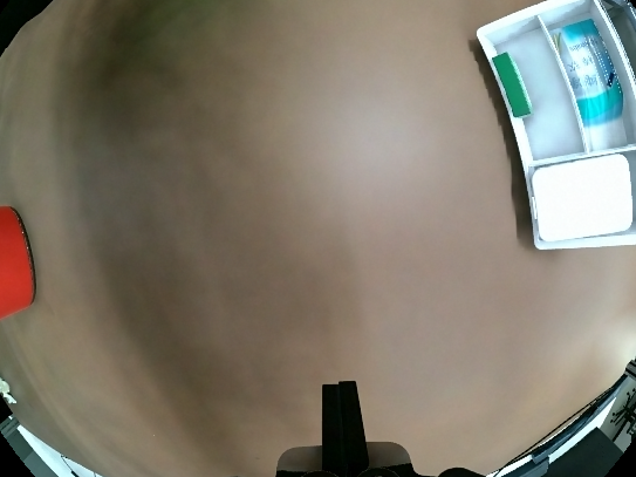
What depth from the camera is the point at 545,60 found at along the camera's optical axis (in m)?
0.148

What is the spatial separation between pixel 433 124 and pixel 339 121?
89mm

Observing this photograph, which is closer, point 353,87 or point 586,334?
point 353,87

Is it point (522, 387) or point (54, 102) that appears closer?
point (54, 102)

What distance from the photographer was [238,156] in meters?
0.216

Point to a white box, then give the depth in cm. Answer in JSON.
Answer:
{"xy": [579, 188], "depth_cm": 15.2}

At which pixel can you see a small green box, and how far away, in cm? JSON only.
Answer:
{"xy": [521, 111], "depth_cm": 17.4}

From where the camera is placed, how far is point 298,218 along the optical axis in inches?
8.88

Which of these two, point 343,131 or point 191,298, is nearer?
point 343,131

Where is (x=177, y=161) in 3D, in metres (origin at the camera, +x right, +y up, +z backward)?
(-0.134, 0.072, -0.217)

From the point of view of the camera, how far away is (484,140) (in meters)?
0.210

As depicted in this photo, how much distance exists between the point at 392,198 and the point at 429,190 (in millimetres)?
36

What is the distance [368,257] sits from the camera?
23.1 centimetres

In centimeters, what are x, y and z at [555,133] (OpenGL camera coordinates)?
(24.4, 10.3, -17.5)

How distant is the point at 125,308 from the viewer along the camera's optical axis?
0.247m

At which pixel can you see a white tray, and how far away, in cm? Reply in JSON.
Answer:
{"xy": [559, 118], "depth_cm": 16.5}

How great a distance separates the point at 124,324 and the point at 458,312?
383 millimetres

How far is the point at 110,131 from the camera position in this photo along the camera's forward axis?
211 mm

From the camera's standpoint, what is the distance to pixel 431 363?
25.2 cm

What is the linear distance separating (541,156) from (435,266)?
0.172m
